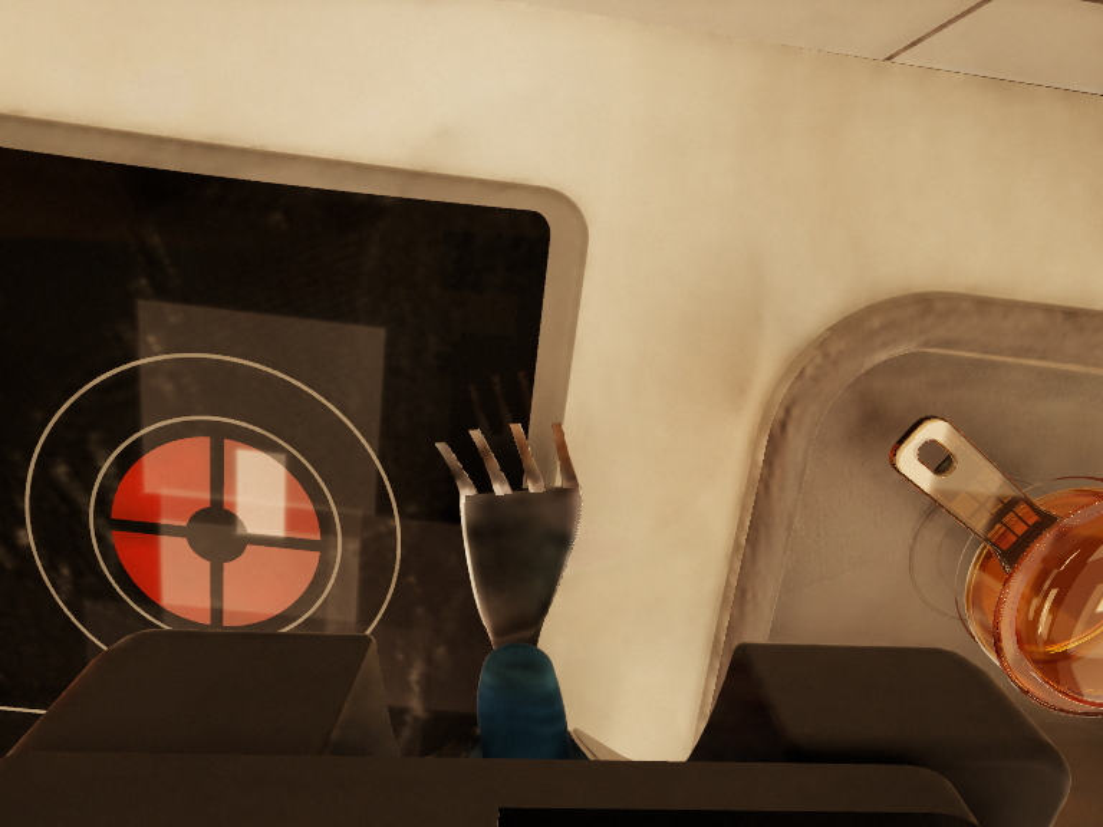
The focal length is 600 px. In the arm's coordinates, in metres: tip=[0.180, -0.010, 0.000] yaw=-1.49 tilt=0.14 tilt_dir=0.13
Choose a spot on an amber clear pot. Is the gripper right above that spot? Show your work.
Amber clear pot: pixel (960, 497)
Where the gripper would land: (522, 687)
Error right in the image ≈ 0.141 m
Error up in the image ≈ 0.045 m
Image right, in the arm's axes = (cos(yaw), sin(yaw)) = (cos(-1.49), sin(-1.49)) = (0.081, -0.997)
Image up, in the arm's axes = (-sin(yaw), cos(yaw)) = (0.997, 0.081)
Move = error right · image right + error up · image up = 0.141 · (0.081, -0.997) + 0.045 · (0.997, 0.081) = (0.056, -0.137) m
Goal = tip + move = (0.180, -0.010) + (0.056, -0.137) = (0.236, -0.147) m
Length of the move = √(0.056² + (-0.137)²) = 0.148 m
Lined up (within 0.02 m)? 0.148 ≥ 0.02, so no
